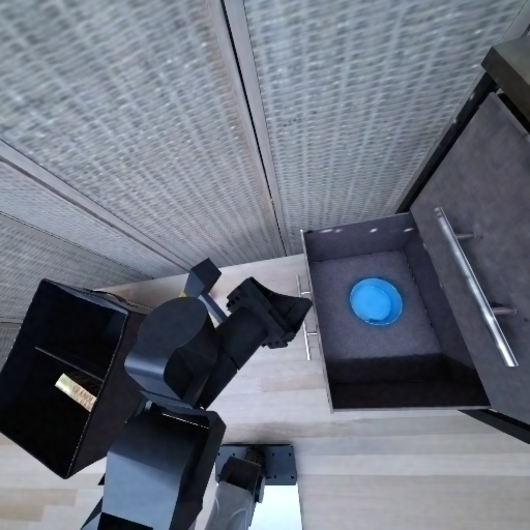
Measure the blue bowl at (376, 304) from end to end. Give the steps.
Real size ≈ 11.8 cm
Edge pixels: (375, 278), (375, 324)
Size in pixels = 324 - 278 = 46 px
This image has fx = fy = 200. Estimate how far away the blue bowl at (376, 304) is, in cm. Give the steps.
Depth = focal length · real size / size in pixels = 200 · 11.8 / 46 = 51.3 cm
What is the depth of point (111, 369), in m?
0.425
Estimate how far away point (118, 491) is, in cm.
14.4
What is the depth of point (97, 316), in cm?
69.0
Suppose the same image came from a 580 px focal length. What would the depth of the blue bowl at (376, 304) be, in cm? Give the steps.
Depth = focal length · real size / size in pixels = 580 · 11.8 / 46 = 148.8 cm
